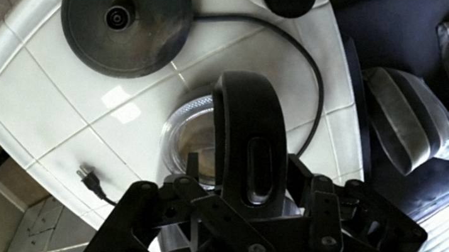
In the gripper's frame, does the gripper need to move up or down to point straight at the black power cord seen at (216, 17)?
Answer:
up
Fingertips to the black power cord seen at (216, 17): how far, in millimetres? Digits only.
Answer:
169
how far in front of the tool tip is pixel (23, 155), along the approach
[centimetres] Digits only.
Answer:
19.6
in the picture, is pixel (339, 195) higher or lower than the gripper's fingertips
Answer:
lower
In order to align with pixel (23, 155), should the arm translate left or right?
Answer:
left
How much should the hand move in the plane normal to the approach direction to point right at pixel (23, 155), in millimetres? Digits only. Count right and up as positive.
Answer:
[-354, -81]
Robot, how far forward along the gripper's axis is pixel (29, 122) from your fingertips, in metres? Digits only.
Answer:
0.176
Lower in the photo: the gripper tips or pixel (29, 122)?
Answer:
the gripper tips
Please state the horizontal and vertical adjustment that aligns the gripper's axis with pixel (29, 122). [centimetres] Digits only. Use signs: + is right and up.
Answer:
[-30.3, -1.4]
